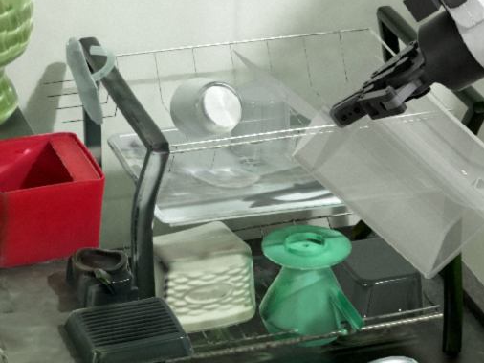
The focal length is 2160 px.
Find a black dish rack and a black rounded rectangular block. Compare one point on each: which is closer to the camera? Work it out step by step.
Black dish rack: pixel (145, 181), depth ≈ 241.7 cm
Black rounded rectangular block: pixel (100, 354), depth ≈ 201.9 cm
Compare the depths: 201.9 < 241.7
Closer to the camera: black rounded rectangular block
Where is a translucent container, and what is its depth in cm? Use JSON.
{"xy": [297, 105], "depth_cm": 253.9}
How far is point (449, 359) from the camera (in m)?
2.652
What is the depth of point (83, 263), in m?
2.149
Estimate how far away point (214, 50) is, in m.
2.759
